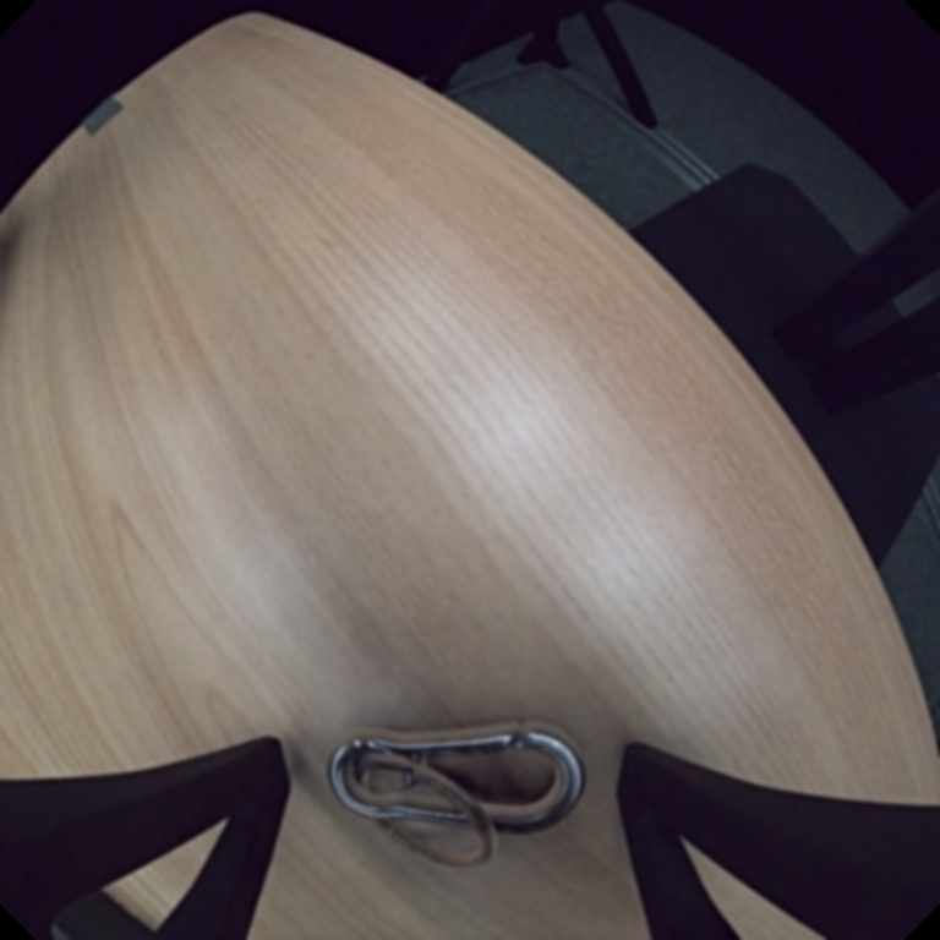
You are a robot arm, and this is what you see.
In tool coordinates, the vertical delta from the gripper's pointing axis to the spot at (251, 640) is 1 inch up.
The left/right gap between the gripper fingers and the spot at (260, 94) measures 3 inches left.
For the jaws to reach the spot at (438, 353), they need to travel 0 inches left, 3 inches up and 1 inch forward.
With the gripper as reference, the spot at (251, 640) sits to the left.
